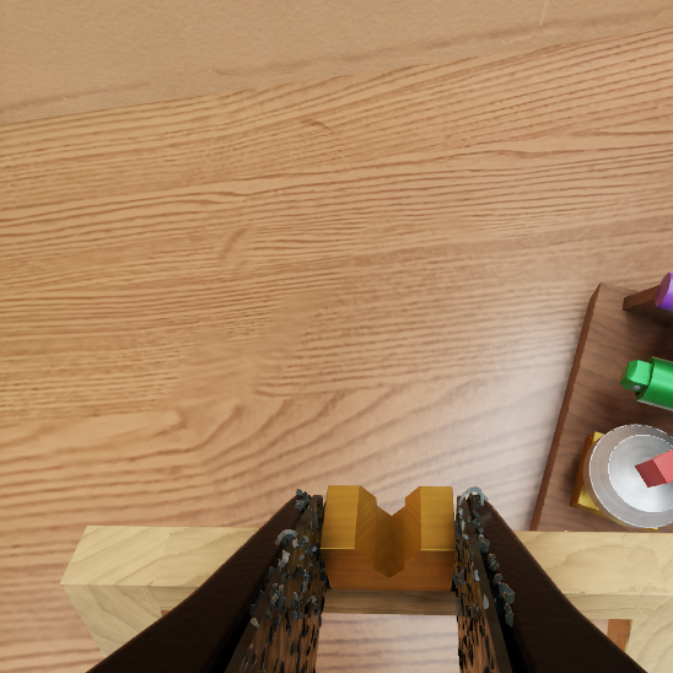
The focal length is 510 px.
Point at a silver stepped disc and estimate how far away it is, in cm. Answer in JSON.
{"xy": [619, 470], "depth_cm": 21.3}
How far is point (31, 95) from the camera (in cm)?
37.1
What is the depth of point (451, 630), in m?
0.261
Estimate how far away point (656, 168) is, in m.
0.333
